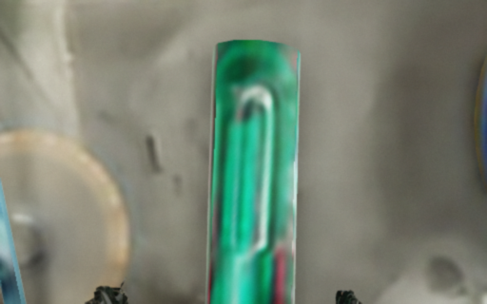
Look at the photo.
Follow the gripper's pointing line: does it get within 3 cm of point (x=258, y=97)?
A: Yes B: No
B: No
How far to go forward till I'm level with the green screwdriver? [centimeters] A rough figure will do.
2 cm.
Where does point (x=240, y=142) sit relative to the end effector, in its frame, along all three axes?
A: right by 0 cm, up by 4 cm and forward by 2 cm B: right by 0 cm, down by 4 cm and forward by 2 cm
A: right by 0 cm, up by 4 cm and forward by 2 cm
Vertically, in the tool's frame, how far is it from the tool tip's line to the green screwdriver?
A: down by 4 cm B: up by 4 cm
B: up by 4 cm
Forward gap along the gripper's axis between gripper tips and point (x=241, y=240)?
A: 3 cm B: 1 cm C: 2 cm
B: 1 cm
